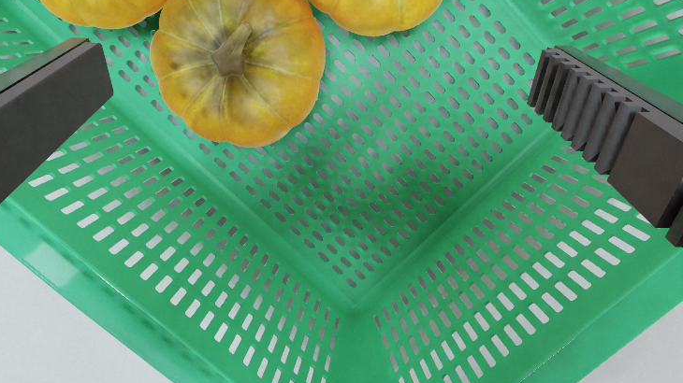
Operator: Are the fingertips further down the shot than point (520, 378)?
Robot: Nope.
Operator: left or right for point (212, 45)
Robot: In this image, point (212, 45) sits on the gripper's left.
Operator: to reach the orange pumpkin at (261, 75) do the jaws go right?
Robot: Nope
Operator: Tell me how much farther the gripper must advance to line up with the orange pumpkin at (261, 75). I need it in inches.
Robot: Looking down the gripper's axis, the fingertips are behind the orange pumpkin at (261, 75) by 3.6 inches.
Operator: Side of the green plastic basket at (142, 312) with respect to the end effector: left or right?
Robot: In this image, the green plastic basket at (142, 312) sits on the gripper's left.
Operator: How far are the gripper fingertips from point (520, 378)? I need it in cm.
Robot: Point (520, 378) sits 14.4 centimeters from the gripper's fingertips.
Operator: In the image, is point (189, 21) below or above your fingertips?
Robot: In the image, point (189, 21) is above the fingertips.
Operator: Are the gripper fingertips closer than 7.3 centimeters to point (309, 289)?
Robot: Nope
